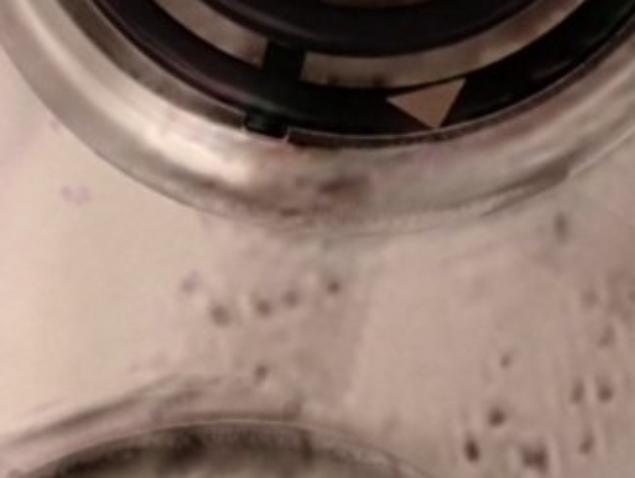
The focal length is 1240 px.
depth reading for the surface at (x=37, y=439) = 7.6 in.
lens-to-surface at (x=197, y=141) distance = 7.4 in.
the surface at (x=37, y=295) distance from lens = 7.7 in.
